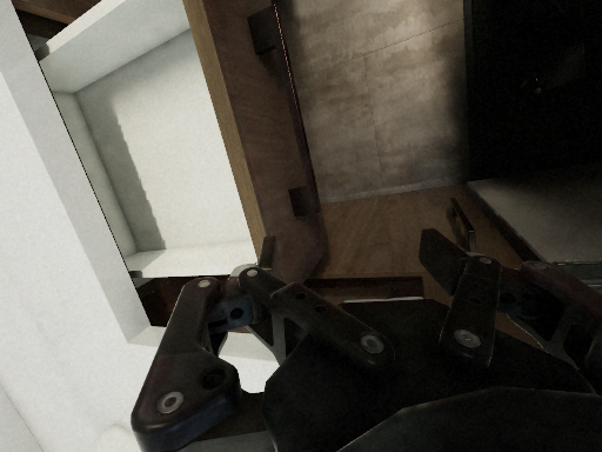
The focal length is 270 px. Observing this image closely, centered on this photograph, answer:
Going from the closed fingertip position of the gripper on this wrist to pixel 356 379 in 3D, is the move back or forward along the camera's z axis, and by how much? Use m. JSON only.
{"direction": "back", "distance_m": 0.104}

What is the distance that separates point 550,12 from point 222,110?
32.47 inches

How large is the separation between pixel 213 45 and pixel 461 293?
0.260 metres

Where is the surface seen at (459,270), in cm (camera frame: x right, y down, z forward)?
(7.3, 2.0, 12.4)

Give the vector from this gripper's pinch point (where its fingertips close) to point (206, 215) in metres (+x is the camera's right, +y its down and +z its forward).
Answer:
(-0.181, -0.024, 0.266)

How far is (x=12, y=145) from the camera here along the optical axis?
0.310 meters

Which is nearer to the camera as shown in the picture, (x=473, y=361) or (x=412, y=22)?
(x=473, y=361)

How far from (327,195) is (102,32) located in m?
0.858

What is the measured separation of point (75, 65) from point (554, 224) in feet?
2.451

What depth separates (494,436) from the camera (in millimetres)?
33

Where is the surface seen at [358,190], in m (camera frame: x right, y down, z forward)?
(0.222, -0.139, 1.041)

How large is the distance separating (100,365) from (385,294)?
1.450 ft

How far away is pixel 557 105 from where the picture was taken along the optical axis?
752 mm

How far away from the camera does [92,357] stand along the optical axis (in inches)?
16.31

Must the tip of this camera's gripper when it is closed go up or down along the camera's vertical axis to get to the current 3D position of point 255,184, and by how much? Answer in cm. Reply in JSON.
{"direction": "up", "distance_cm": 4.9}

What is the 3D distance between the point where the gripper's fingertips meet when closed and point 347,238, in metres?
0.428

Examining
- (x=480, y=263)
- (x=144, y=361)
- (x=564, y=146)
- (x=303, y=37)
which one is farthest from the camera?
(x=303, y=37)

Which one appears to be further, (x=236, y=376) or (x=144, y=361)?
(x=144, y=361)

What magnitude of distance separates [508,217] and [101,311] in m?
0.673

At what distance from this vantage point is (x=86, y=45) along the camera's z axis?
331 mm

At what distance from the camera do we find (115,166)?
1.564ft

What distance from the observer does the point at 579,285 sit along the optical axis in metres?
0.097

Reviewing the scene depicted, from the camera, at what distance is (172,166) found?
43.0 centimetres

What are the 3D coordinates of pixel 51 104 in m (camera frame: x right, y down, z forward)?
(-0.292, -0.142, 0.313)

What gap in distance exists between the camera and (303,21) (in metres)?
0.922

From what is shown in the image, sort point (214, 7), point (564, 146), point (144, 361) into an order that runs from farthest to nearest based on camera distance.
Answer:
point (564, 146) → point (144, 361) → point (214, 7)

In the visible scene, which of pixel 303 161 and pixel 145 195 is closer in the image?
pixel 303 161
